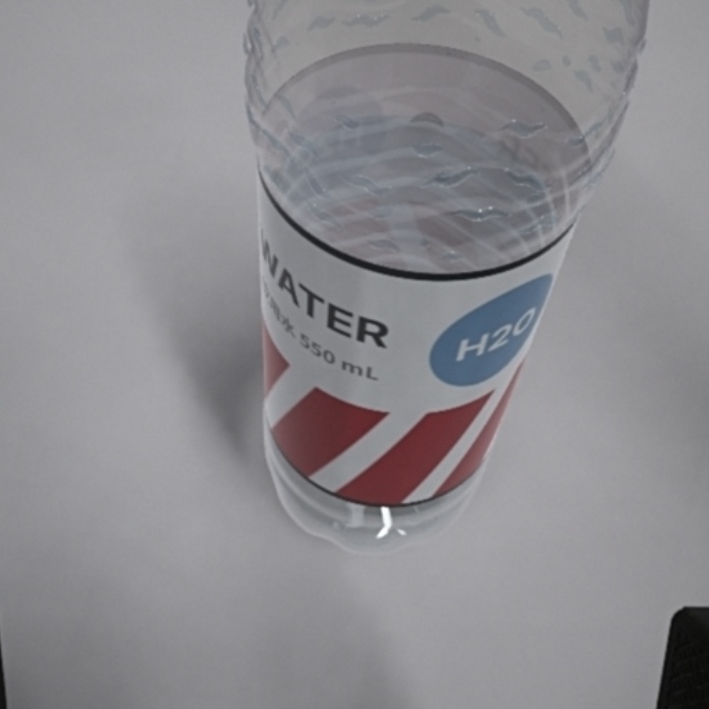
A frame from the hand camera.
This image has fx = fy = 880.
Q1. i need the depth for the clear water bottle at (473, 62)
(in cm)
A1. Approximately 11.6 centimeters.

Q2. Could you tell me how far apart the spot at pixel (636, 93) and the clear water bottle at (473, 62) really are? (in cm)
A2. I get 30.0 centimeters.

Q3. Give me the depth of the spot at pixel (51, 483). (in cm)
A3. About 26.0 centimeters.

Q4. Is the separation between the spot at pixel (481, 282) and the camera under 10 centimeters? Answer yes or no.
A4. No.

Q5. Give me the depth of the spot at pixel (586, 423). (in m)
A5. 0.284 meters or so.

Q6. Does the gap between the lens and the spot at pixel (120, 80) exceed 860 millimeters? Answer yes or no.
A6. No.

